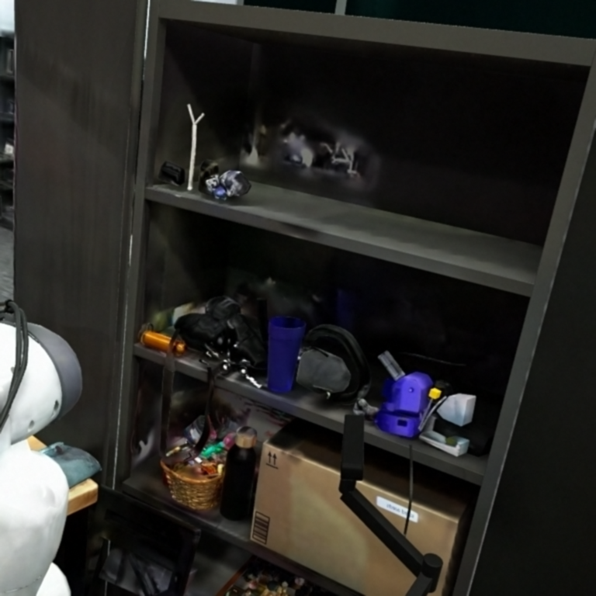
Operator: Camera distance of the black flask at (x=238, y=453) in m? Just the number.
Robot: 1.6
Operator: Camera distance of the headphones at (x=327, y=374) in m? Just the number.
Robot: 1.4
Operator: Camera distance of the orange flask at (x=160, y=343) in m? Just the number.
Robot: 1.6
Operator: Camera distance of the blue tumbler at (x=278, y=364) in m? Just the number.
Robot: 1.5
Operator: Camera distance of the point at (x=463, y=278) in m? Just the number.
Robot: 1.2
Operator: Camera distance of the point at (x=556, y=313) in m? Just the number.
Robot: 1.1
